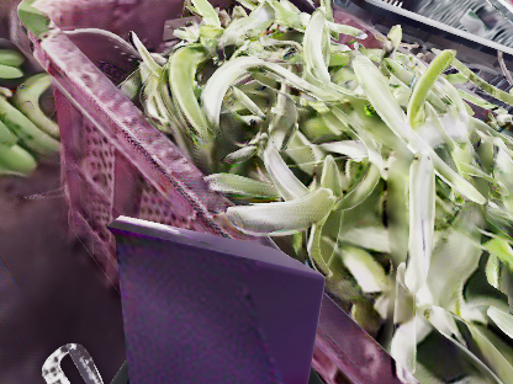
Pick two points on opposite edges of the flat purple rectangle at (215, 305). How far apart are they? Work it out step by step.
Physical span ≈ 4.7 cm
Edges: (122, 305), (321, 305)
Apparent span = 321 − 122 = 199 px
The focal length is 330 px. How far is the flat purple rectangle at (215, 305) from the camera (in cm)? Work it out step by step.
Depth = focal length × physical span / apparent span = 330 × 4.7 / 199 = 7.8 cm
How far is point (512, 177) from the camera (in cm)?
20.8
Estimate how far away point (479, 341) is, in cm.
16.0
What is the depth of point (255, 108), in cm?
20.2
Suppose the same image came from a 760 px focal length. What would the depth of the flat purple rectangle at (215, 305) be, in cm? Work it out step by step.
Depth = focal length × physical span / apparent span = 760 × 4.7 / 199 = 17.9 cm
